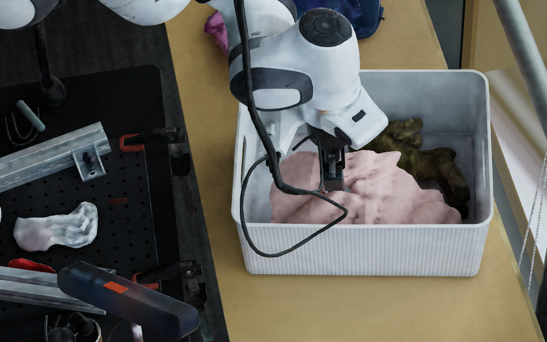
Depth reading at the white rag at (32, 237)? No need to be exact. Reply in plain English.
About 2.2 meters from the camera.
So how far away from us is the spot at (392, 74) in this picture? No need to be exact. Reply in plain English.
About 2.2 meters from the camera.
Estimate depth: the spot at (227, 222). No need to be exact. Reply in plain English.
The camera is 2.2 meters from the spot at (227, 222).
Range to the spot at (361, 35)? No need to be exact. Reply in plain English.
I'd estimate 2.4 meters.
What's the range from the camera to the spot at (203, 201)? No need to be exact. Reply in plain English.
I'd say 2.2 meters.
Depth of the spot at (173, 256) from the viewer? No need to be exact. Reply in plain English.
2.2 meters, roughly.
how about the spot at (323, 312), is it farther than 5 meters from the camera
no
